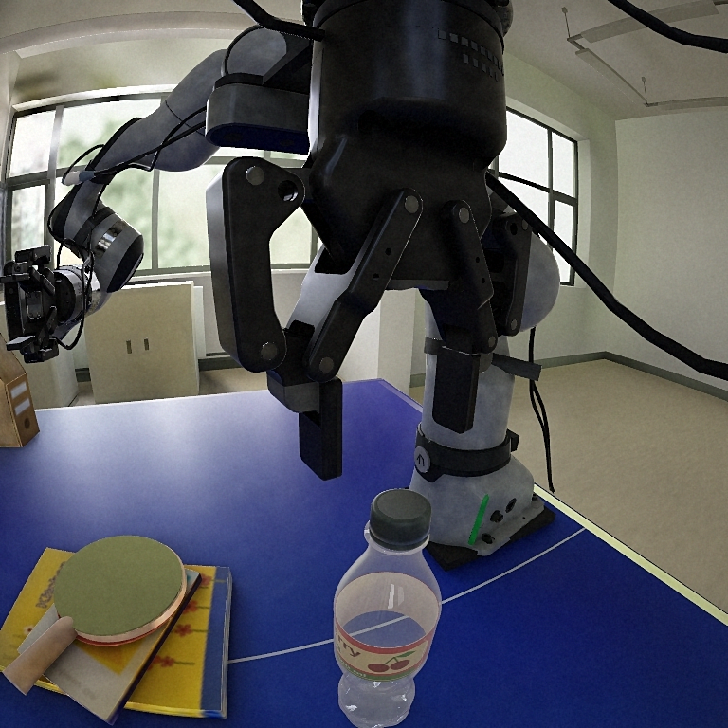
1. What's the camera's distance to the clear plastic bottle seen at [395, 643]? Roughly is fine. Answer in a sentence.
Measured from the camera, the clear plastic bottle seen at [395, 643] is 16 cm away.
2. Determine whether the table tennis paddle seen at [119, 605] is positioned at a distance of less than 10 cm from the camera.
nope
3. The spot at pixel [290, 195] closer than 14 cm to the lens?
yep
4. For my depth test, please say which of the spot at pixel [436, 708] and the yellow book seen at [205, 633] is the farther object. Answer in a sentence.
Of the spot at pixel [436, 708] and the yellow book seen at [205, 633], the more remote from the camera is the yellow book seen at [205, 633].
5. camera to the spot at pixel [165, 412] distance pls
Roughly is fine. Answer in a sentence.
Measured from the camera, the spot at pixel [165, 412] is 82 cm away.
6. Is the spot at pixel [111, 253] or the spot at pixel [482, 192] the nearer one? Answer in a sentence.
Of the spot at pixel [111, 253] and the spot at pixel [482, 192], the shallower in depth is the spot at pixel [482, 192].
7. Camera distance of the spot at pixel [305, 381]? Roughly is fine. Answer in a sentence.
Looking through the camera, the spot at pixel [305, 381] is about 12 cm away.
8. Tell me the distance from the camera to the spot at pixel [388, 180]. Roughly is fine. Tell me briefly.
The depth of the spot at pixel [388, 180] is 11 cm.
